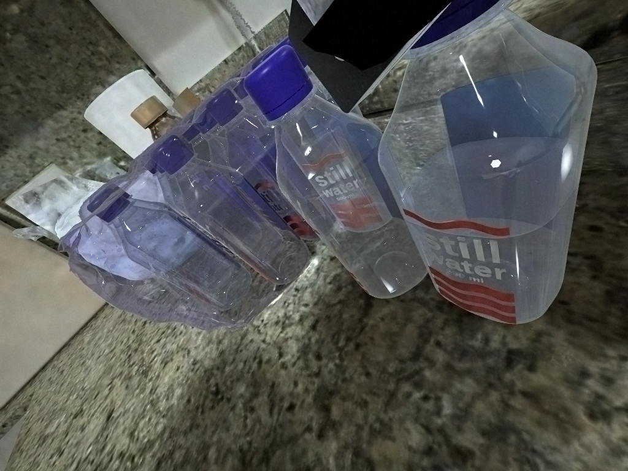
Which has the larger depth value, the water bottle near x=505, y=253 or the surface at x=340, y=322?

The surface at x=340, y=322.

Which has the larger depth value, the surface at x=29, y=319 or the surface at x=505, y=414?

The surface at x=29, y=319.

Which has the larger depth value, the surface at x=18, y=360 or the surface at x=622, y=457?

The surface at x=18, y=360.

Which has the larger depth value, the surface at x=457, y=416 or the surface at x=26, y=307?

The surface at x=26, y=307.

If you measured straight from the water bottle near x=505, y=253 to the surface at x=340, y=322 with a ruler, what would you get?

0.146 m.

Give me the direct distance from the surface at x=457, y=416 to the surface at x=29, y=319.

0.793 m.

